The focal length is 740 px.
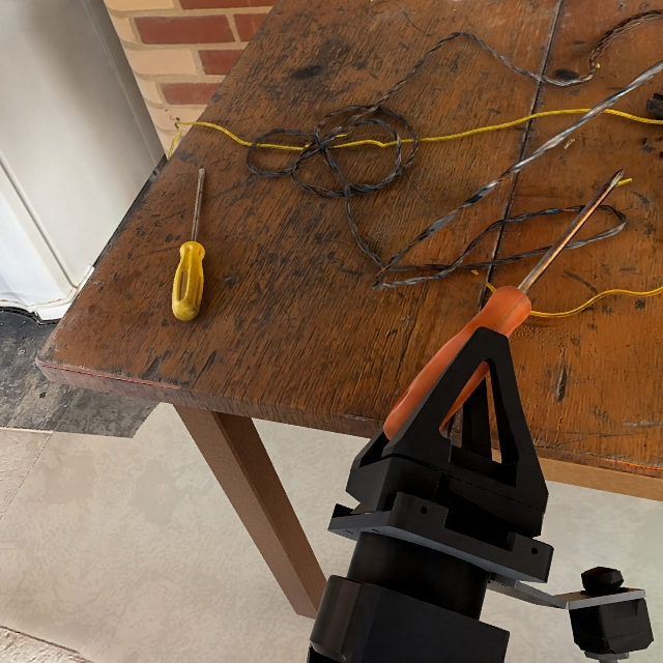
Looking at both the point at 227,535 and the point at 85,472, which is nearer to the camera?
the point at 227,535

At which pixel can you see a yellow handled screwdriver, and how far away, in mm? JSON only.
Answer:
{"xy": [193, 276], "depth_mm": 609}

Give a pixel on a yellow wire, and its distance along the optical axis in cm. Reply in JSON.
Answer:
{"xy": [564, 315], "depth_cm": 53.9}

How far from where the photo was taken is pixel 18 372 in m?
1.589

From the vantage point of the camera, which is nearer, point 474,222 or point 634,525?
point 474,222

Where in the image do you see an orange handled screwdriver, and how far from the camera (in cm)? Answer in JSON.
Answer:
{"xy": [515, 303], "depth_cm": 34.7}

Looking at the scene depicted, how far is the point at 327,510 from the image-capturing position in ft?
4.135

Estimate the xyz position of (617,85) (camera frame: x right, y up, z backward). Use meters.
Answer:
(0.273, 0.235, -0.710)

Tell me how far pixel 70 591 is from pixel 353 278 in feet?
3.001

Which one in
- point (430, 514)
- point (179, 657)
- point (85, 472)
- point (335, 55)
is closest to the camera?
point (430, 514)

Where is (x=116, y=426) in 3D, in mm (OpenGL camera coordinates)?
(-419, -185, -1451)

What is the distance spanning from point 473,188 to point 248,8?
0.772 m

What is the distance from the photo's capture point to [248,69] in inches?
33.64

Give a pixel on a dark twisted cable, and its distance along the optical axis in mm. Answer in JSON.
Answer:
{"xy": [306, 155], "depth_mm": 697}

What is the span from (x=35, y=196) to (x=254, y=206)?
98.3 cm

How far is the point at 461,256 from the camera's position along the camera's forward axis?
0.586 meters

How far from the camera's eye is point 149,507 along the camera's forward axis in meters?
1.322

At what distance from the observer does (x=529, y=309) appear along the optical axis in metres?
0.352

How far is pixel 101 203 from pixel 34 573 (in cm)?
83.7

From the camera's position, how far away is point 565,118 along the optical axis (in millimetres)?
691

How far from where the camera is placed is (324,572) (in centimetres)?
119.1
